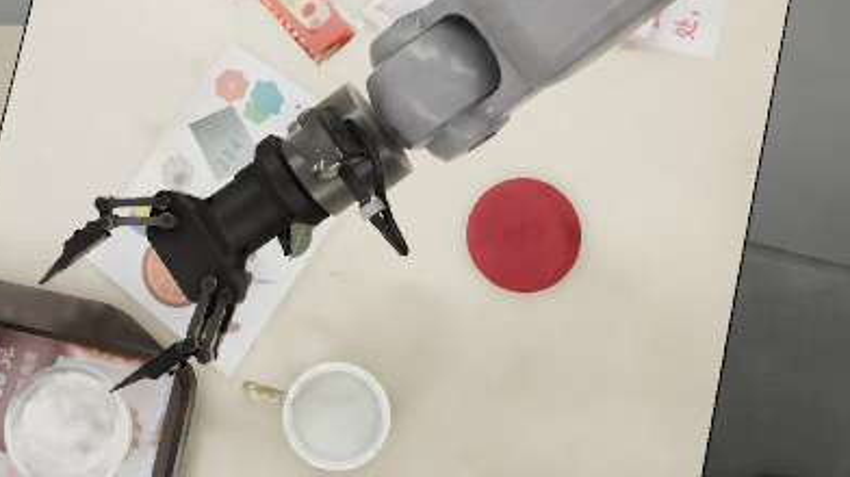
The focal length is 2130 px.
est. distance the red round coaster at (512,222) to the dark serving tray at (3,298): 0.40 m.
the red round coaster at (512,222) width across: 0.09 m.
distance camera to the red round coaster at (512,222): 1.65 m.
